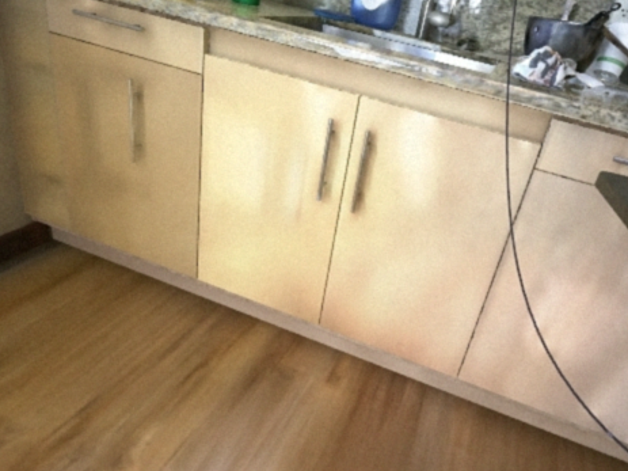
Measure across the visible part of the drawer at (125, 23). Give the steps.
Real size ≈ 10.6 cm
Edges: (118, 50), (130, 8)
Size in pixels = √((130 − 118)² + (50 − 8)²) = 44 px
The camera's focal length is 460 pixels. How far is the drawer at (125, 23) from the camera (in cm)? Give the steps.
Distance = focal length × real size ÷ size in pixels = 460 × 10.6 ÷ 44 = 110.8 cm
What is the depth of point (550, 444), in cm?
121.6
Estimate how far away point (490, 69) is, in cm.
132.8
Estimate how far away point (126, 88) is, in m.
1.156
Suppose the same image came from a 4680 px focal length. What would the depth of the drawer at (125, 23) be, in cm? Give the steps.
Distance = focal length × real size ÷ size in pixels = 4680 × 10.6 ÷ 44 = 1127.5 cm
